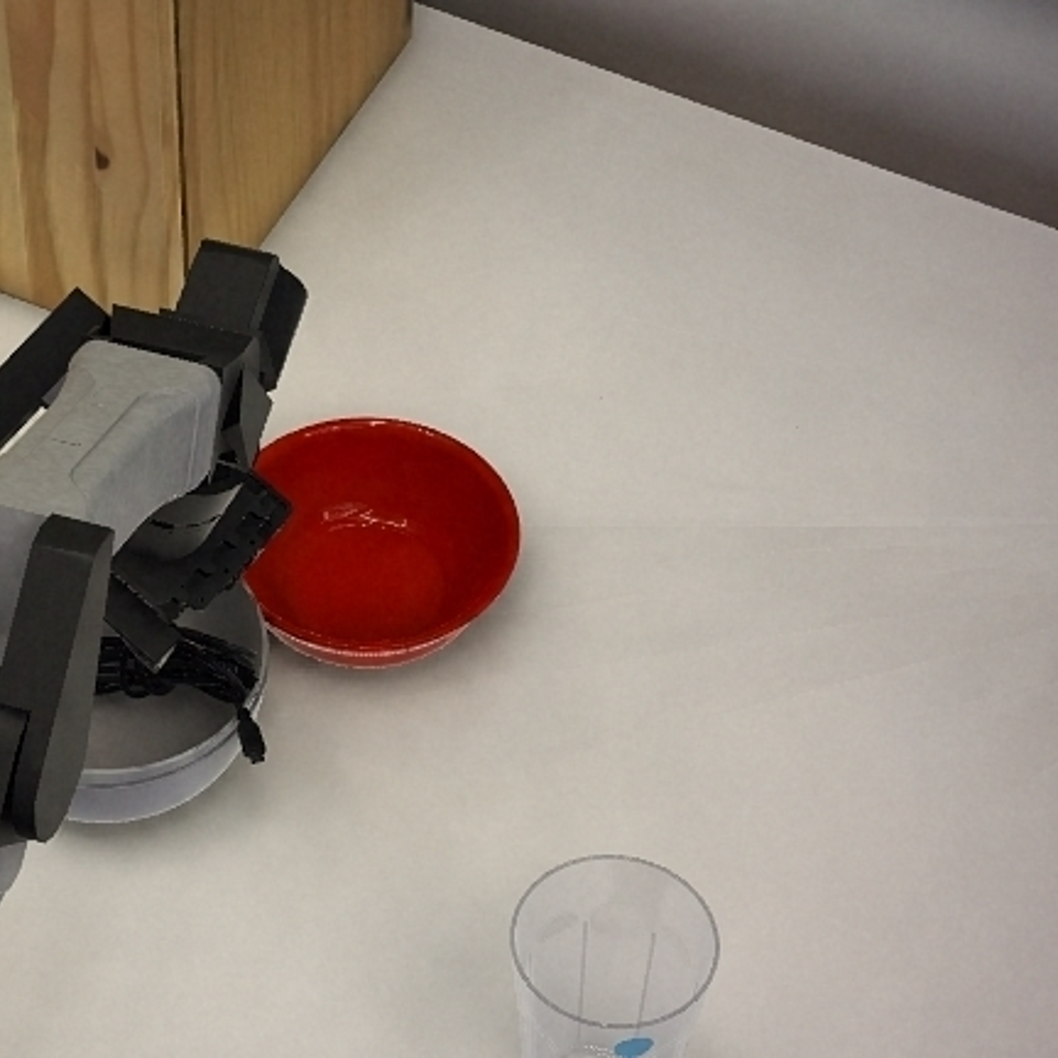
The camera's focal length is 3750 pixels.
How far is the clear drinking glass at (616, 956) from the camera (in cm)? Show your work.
Actual size ~ 9.5 cm
Opposite edges: (512, 956), (719, 956)
Apparent size = 719 - 512 = 207 px
Depth = focal length * actual size / apparent size = 3750 * 9.5 / 207 = 172.1 cm
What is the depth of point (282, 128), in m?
2.17
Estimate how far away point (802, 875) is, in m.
1.90
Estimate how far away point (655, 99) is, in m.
2.27
